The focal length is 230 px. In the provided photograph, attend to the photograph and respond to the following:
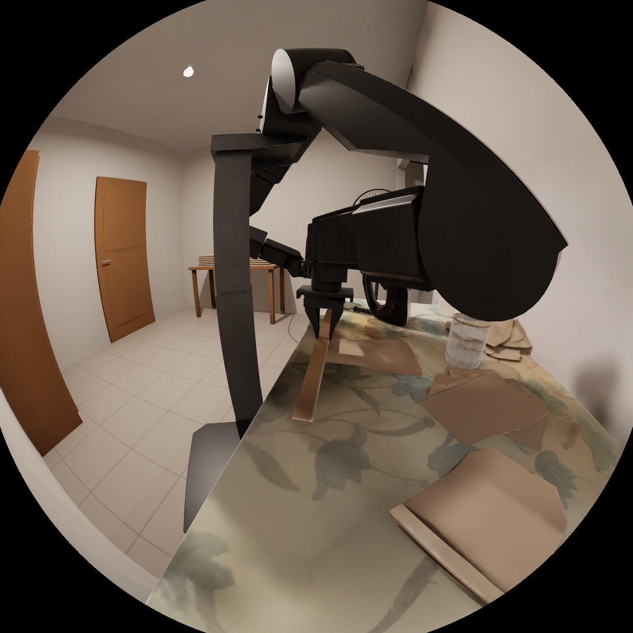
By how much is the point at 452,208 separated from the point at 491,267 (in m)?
0.04

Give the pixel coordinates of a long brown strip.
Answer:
(316, 367)

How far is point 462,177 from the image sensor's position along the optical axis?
0.10m

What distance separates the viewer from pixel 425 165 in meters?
1.29

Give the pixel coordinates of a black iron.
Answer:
[390, 315]

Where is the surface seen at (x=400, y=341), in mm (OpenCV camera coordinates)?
(195, 59, 513)

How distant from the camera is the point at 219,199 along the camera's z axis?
0.37 metres

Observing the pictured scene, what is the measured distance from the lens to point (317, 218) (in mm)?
321

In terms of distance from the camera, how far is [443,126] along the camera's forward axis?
104 mm

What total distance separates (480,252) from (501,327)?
0.62 metres

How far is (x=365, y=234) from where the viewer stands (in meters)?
0.20

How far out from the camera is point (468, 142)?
0.317 ft

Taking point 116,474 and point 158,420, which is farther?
point 158,420

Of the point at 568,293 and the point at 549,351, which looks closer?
the point at 568,293

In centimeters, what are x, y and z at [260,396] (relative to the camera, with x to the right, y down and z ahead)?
(-13.5, 19.4, 52.3)

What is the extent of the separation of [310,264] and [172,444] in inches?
51.51

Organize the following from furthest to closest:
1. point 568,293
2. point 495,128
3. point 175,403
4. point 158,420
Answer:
point 175,403 → point 158,420 → point 495,128 → point 568,293

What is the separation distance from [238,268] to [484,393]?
0.50m

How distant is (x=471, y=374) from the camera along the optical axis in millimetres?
362
